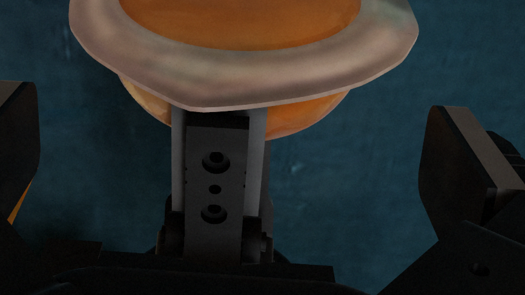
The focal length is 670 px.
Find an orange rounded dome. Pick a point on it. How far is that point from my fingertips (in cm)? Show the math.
Where the fingertips would meet: pixel (229, 121), depth ≈ 15.4 cm
Orange rounded dome: pixel (149, 4), depth ≈ 16.4 cm
Ahead = object depth − fingertip depth = 16.4 − 15.4 = 1.0 cm
Right of the fingertips ≈ -2.0 cm
Down from the fingertips ≈ -2.8 cm
Straight-line distance = √(ahead² + right² + down²) = √(1.0² + (-2.0)² + (-2.8)²) = 3.6 cm
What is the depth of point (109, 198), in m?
0.501
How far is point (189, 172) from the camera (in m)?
0.154
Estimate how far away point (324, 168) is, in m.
0.473
